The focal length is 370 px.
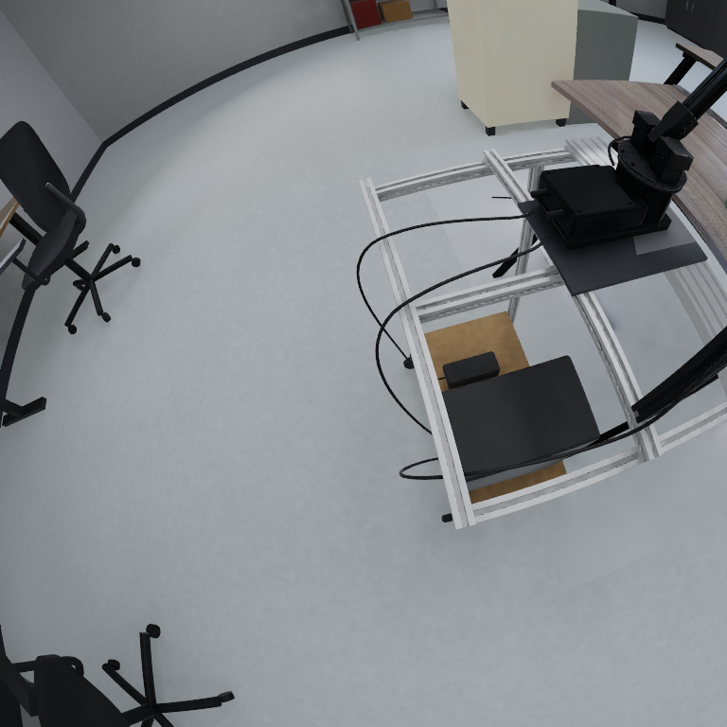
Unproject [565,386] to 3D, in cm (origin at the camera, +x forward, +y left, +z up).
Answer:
(56.1, -34.6, -4.0)

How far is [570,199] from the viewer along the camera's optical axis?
34.3cm

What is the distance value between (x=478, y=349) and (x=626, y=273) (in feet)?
1.949

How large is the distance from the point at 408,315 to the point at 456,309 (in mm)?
67

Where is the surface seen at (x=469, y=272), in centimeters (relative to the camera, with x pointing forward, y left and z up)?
(38.7, -11.7, 10.1)

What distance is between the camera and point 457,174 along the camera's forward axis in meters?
0.518

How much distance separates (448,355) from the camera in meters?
0.959

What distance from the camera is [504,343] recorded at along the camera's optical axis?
0.935 m

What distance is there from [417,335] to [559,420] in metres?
0.329

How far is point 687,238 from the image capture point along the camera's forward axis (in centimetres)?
34.9

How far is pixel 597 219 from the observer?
33.5cm

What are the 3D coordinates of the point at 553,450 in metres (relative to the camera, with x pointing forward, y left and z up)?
(0.526, -0.306, -0.140)

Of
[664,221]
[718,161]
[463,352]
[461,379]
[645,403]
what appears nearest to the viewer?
[645,403]

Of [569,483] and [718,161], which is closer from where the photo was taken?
[569,483]

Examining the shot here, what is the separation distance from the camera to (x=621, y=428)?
29.13 inches

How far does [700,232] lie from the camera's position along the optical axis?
358 millimetres

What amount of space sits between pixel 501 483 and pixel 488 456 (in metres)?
0.307

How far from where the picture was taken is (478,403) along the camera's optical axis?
0.589m

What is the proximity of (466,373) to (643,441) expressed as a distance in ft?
1.981

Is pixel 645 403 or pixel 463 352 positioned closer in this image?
pixel 645 403

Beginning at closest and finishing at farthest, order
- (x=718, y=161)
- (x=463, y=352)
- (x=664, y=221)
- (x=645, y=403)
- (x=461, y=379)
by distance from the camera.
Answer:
(x=645, y=403) → (x=664, y=221) → (x=718, y=161) → (x=461, y=379) → (x=463, y=352)

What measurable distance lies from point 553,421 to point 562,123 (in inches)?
72.65
